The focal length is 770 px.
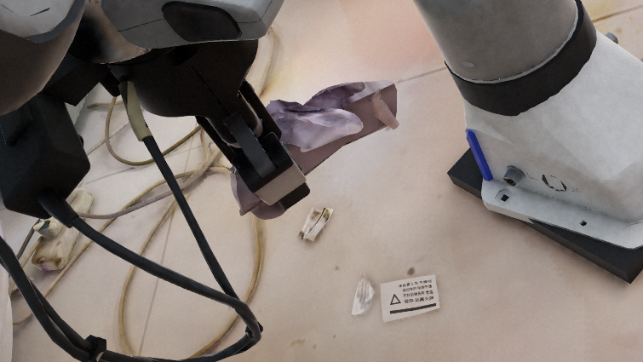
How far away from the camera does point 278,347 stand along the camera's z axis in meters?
0.739

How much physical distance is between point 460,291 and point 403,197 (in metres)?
0.133

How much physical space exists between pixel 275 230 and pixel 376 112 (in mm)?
376

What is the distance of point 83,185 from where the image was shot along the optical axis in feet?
3.538

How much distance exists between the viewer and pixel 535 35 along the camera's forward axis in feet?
1.833

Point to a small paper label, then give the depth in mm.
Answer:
(393, 293), 704 mm

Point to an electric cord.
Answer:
(255, 267)

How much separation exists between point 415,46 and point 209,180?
0.298 meters

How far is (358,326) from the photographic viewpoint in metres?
0.708

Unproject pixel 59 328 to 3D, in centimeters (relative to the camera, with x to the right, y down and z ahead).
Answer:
(-10.8, 6.1, 31.4)

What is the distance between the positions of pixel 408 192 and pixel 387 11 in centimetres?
30.0

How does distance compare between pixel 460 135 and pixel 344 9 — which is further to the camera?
pixel 344 9

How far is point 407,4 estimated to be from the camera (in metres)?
0.959

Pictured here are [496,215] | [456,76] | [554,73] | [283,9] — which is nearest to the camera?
[554,73]

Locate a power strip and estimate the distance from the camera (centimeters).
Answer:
(49,258), 97.4 centimeters

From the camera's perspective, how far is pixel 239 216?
0.878m

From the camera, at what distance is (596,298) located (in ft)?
2.005

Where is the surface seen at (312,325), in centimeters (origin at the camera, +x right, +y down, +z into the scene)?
(-0.8, 13.9, 73.4)

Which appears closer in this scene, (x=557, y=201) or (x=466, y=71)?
(x=466, y=71)

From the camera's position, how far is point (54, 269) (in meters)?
0.989
